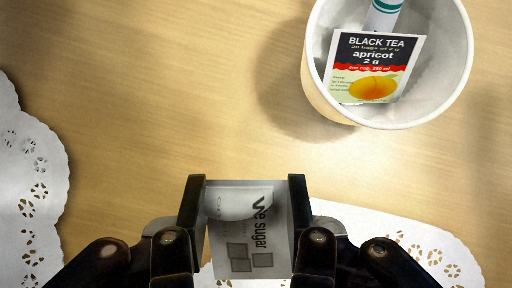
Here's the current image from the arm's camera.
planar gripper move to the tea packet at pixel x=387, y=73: right 9.0 centimeters; up 1.3 centimeters
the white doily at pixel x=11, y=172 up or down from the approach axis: down
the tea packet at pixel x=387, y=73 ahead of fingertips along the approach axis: 11.7 centimeters
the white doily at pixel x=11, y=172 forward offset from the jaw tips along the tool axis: 11.2 centimeters
